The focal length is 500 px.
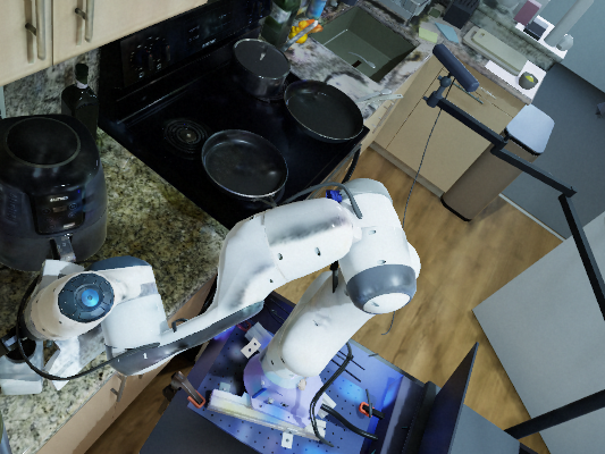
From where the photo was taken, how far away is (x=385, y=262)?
0.726 meters

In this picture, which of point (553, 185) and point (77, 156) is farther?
point (553, 185)

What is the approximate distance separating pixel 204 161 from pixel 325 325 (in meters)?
0.761

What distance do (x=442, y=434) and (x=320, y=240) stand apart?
729mm

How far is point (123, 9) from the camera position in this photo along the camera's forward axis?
2.822ft

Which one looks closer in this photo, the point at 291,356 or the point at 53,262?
the point at 53,262

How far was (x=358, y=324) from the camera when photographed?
0.944 metres

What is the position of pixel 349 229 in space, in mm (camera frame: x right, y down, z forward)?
(65, 4, 708)

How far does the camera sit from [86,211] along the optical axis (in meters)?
1.081

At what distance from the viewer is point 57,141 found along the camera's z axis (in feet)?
3.374

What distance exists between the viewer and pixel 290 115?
176.1cm

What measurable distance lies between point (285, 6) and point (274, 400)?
1.525 m

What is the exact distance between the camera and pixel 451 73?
55.19 inches

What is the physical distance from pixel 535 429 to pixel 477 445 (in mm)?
170

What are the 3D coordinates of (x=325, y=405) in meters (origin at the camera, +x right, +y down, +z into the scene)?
(0.058, 0.459, 1.292)

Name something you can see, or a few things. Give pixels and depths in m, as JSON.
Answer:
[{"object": "large black frying pan", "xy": [266, 169], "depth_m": 1.596}, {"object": "dark pan", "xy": [309, 107], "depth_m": 1.877}, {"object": "dark saucepan", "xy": [263, 89], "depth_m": 1.771}, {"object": "black air fryer", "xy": [17, 178], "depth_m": 0.955}]

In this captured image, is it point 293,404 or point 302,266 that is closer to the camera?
point 302,266

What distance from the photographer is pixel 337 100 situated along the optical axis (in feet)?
6.401
